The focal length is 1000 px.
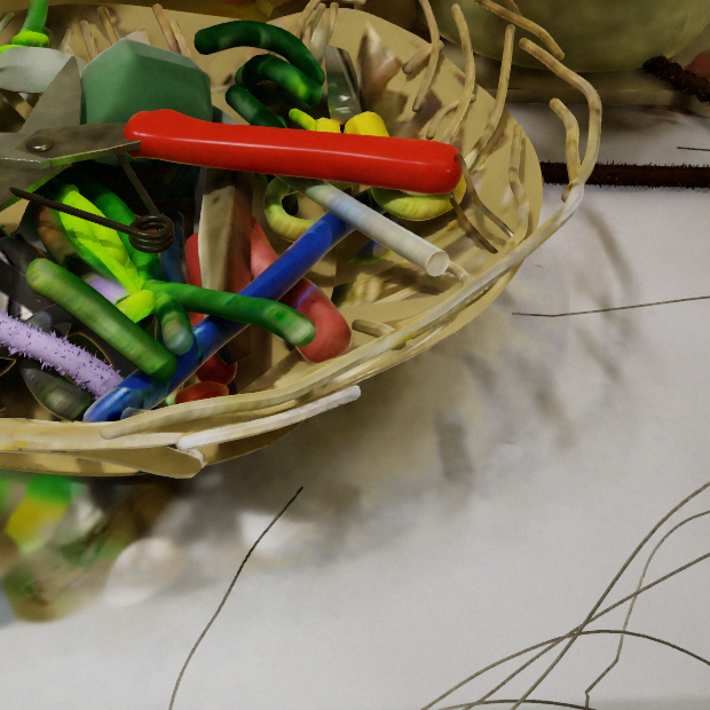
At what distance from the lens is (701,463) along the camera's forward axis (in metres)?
0.28

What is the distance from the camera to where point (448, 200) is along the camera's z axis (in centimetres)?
29.4

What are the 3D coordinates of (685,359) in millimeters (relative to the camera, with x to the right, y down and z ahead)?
(100, 1, 313)

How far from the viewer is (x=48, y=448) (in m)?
0.18

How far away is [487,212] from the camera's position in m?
0.27

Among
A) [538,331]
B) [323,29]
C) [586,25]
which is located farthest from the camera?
[586,25]

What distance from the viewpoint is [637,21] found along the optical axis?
43.4cm

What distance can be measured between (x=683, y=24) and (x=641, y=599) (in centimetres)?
30.2

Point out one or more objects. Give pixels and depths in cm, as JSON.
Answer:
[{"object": "translucent glue stick", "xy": [415, 249], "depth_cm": 26.0}]

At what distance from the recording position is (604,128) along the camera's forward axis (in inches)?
17.07

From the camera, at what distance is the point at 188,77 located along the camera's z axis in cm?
33.1

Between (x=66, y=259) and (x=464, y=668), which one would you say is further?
(x=66, y=259)

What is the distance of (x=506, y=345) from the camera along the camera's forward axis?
31.1 centimetres

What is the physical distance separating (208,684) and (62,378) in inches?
3.24

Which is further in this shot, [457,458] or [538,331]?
[538,331]

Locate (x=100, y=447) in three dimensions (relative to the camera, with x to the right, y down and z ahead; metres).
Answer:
(-0.048, 0.017, 0.185)

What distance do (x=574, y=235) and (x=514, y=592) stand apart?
16.6 cm
